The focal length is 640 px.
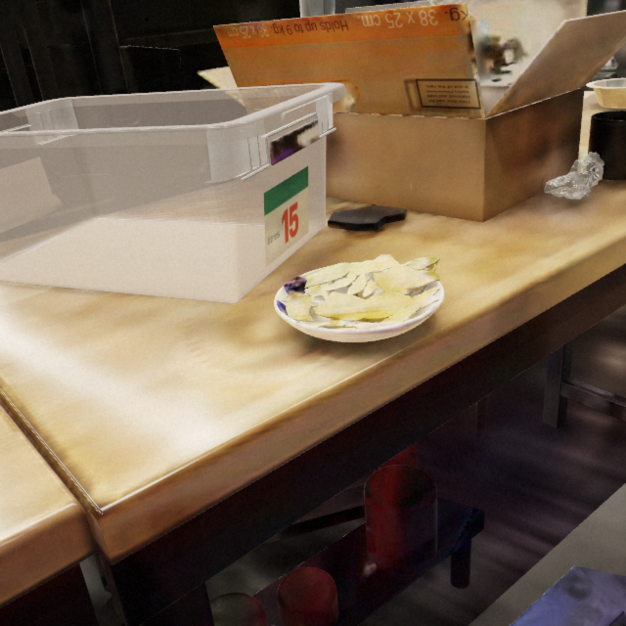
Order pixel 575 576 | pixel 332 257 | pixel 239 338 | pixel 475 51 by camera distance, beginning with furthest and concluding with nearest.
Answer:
pixel 475 51 → pixel 332 257 → pixel 239 338 → pixel 575 576

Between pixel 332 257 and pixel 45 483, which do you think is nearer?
pixel 45 483

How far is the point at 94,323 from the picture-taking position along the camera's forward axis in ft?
1.907

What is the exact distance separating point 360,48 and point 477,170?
0.638ft

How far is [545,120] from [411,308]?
1.434ft

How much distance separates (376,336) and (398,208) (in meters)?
0.353

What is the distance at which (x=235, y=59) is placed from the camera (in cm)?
88.9

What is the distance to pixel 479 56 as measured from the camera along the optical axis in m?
0.922

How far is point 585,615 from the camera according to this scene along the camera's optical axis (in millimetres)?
230

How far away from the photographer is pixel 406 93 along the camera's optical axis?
735 mm

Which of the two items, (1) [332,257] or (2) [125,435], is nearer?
(2) [125,435]

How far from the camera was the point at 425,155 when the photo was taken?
75.9 centimetres

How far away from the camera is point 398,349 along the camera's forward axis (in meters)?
0.488

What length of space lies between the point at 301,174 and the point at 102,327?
255mm

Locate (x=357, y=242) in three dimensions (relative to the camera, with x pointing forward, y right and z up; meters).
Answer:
(0.718, 0.050, 0.079)

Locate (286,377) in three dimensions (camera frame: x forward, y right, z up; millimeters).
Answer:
(466, -20, -46)

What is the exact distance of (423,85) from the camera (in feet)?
2.338
